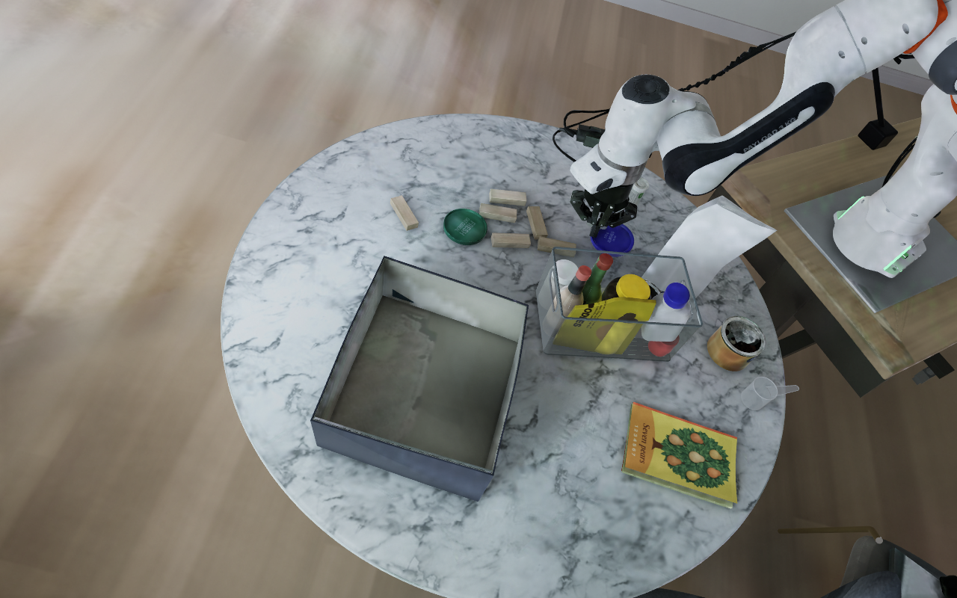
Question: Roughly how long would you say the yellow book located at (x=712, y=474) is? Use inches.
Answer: It comes to about 7.6 in.

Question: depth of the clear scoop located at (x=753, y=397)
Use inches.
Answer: Depth: 47.6 in.

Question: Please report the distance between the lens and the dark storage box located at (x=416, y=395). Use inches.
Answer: It's about 44.1 in away.

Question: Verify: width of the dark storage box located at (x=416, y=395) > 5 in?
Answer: yep

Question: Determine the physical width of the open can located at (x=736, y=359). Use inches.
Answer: My estimate is 4.2 in.

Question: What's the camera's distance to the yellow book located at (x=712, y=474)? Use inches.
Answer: Close to 44.4 in.

